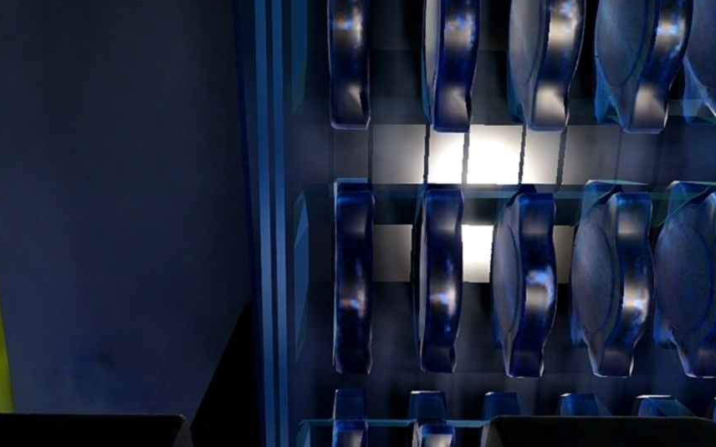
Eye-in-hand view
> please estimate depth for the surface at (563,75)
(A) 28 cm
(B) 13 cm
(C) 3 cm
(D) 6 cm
(B) 13 cm
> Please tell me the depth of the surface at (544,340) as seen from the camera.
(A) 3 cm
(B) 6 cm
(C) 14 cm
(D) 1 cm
(C) 14 cm
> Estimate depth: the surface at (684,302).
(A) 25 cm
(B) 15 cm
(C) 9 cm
(B) 15 cm
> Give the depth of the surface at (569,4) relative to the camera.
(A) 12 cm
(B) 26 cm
(A) 12 cm
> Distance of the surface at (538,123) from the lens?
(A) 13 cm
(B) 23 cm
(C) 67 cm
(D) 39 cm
(A) 13 cm
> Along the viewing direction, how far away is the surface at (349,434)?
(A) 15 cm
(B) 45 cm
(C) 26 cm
(A) 15 cm
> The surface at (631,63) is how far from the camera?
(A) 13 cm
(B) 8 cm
(A) 13 cm
